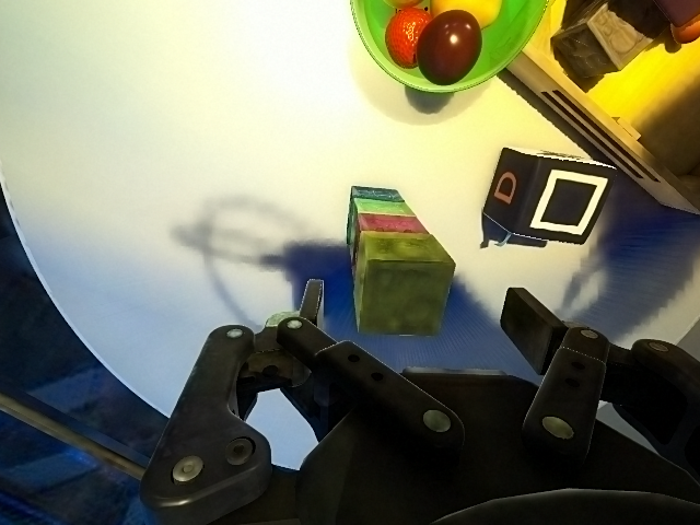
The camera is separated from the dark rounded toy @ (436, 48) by 26.7cm.
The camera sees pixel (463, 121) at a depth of 36.9cm.
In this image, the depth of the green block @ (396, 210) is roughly 32.0cm.
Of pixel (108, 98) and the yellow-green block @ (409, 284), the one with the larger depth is pixel (108, 98).
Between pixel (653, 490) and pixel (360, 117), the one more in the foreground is pixel (653, 490).
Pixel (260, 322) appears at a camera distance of 46.6cm.
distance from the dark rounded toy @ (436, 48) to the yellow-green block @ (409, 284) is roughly 19.4cm
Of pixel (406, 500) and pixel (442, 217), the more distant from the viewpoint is pixel (442, 217).
